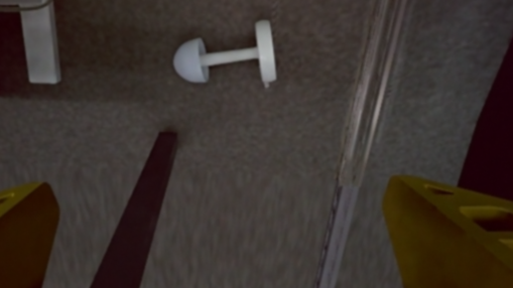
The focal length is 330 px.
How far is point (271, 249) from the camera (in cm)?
87.9
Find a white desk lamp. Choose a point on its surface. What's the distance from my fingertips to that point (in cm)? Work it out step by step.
Where the fingertips would meet: pixel (221, 188), depth: about 9.8 cm
White desk lamp: pixel (194, 63), depth: about 63.4 cm
Forward = object depth - fingertip depth = 63.4 - 9.8 = 53.6 cm
Right of the fingertips: about -5.9 cm
Down from the fingertips: about -11.2 cm
Total distance = sqrt(forward^2 + right^2 + down^2) = sqrt(53.6^2 + (-5.9)^2 + (-11.2)^2) = 55.1 cm
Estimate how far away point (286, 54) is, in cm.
72.0
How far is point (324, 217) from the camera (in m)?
0.851
